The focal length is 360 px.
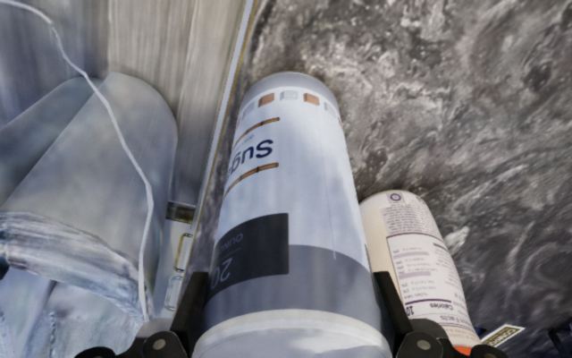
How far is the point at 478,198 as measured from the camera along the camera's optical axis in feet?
1.078

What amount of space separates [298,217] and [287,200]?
1.1cm

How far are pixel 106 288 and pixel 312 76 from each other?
56.8 centimetres

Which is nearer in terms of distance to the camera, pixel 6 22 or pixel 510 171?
pixel 510 171

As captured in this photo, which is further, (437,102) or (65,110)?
(65,110)

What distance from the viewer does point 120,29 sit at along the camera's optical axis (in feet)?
3.413

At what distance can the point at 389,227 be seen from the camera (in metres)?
0.282

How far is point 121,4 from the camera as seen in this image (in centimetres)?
99.7

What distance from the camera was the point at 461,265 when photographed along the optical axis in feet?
1.300

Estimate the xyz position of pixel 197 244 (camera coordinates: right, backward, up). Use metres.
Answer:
(-0.090, -0.367, -0.067)

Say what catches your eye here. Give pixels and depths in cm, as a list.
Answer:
- white cable (140, 266): 54.8 cm
- sugar canister (290, 286): 12.3 cm

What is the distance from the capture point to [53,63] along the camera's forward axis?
1.103 m

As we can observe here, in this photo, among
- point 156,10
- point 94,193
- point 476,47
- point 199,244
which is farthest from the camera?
point 156,10

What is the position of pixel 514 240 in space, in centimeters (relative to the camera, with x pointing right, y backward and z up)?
(23.3, -36.9, -6.3)

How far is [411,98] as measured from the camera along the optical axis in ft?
0.856

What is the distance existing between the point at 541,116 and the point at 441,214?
115mm

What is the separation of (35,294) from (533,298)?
1.017 m

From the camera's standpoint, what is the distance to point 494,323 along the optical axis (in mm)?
484
